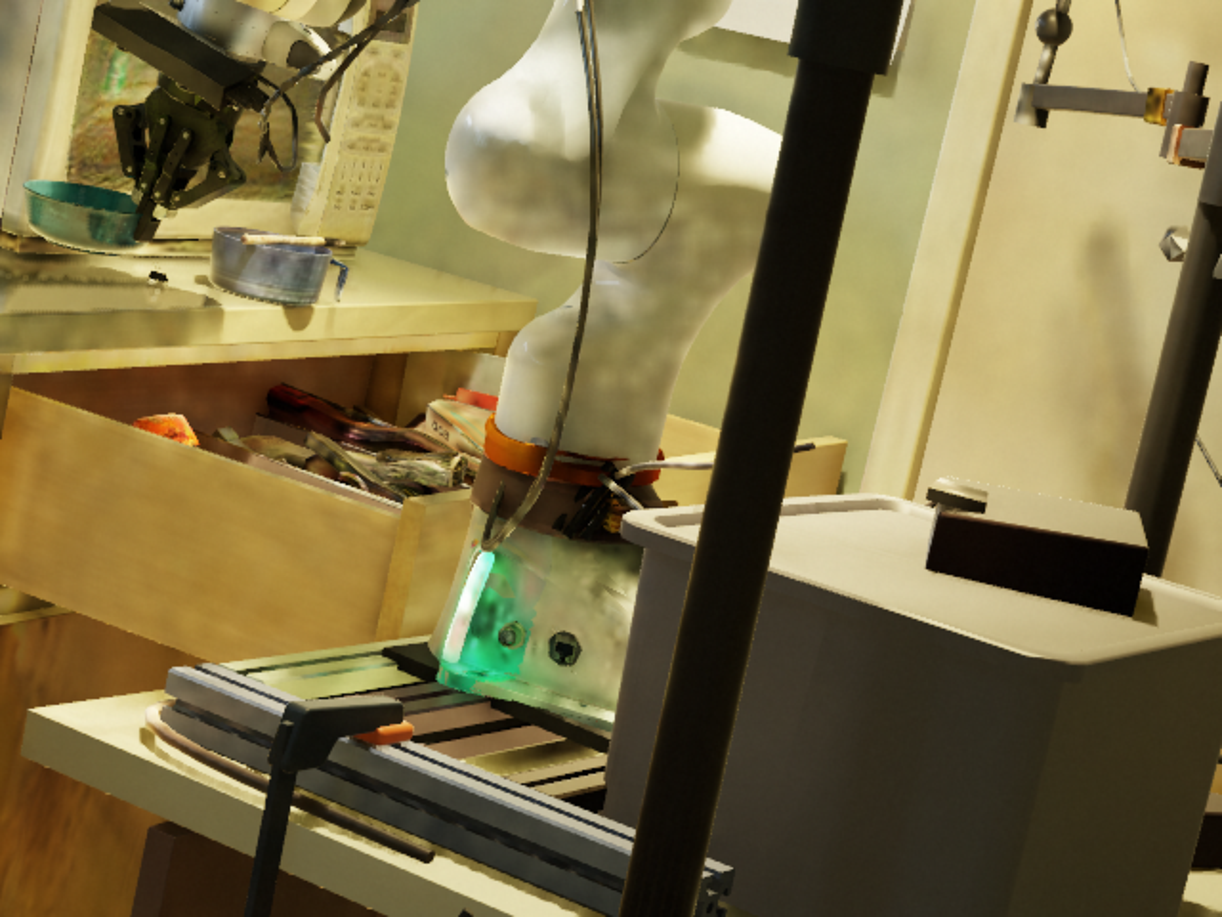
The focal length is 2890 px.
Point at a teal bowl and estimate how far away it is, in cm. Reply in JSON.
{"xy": [84, 220], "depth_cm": 233.5}
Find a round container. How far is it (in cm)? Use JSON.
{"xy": [228, 260], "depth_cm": 252.9}
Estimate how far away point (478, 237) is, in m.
3.001
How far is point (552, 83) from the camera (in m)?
1.799
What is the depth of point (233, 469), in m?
2.183
